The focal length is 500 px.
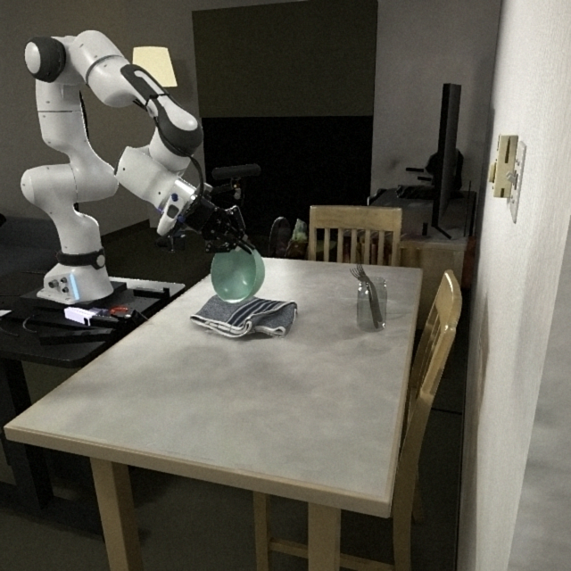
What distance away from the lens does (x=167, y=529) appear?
5.505 feet

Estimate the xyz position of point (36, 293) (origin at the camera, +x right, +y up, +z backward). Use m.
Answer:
(-0.764, -0.026, -1.525)

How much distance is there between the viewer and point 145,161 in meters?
1.07

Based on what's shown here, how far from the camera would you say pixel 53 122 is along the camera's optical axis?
1.31 metres

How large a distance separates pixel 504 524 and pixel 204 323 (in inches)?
37.93

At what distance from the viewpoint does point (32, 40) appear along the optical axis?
1.17m

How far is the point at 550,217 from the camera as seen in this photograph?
1.492 ft

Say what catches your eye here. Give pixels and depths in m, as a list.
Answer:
- clear glass jar [370,302]: 1.306 m
- chair [426,382]: 1.085 m

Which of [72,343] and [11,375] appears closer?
[72,343]

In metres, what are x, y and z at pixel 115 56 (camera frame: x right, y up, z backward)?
(-0.395, 0.532, -1.158)

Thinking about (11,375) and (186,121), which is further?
(11,375)

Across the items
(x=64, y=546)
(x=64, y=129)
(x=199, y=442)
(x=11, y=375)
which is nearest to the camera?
(x=199, y=442)

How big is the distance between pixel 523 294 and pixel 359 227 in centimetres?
171.7

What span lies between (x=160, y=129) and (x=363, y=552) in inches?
54.51

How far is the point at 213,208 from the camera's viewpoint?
1.12m

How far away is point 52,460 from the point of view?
1733 millimetres

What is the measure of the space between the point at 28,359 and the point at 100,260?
0.34m

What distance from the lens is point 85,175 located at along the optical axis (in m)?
1.38
